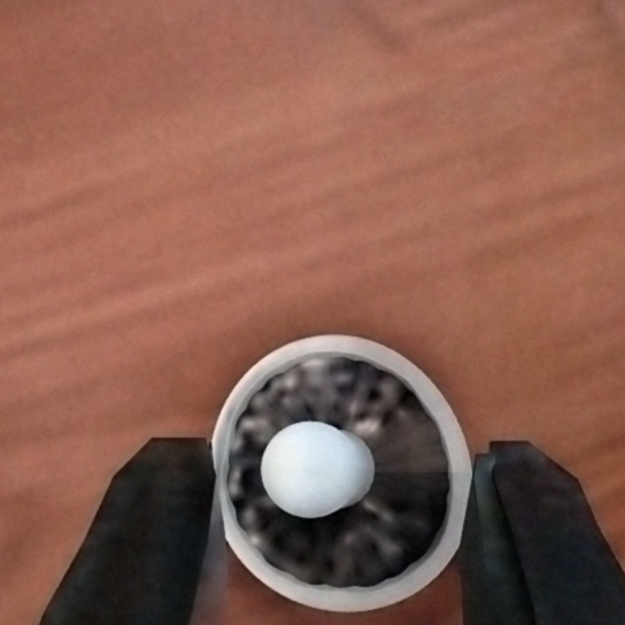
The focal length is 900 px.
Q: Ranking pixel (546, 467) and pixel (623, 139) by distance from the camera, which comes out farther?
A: pixel (623, 139)
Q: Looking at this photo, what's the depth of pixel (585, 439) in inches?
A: 6.7
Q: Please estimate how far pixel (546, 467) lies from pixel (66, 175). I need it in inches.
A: 4.4
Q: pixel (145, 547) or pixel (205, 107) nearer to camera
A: pixel (145, 547)
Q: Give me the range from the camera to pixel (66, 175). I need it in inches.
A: 7.0
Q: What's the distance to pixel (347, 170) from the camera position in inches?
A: 6.9
